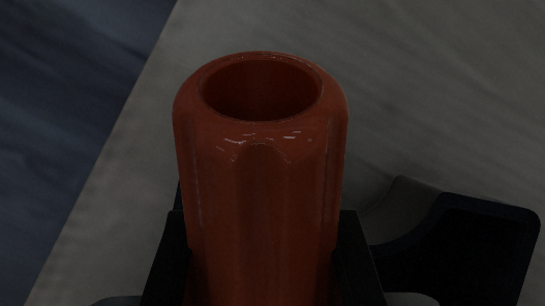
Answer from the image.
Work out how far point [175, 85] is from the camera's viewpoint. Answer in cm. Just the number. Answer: 21.2
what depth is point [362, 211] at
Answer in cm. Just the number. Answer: 22.3
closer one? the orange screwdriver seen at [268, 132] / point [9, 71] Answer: orange screwdriver seen at [268, 132]
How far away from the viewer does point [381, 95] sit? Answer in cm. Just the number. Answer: 21.4
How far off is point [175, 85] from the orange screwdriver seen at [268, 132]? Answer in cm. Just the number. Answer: 12.6
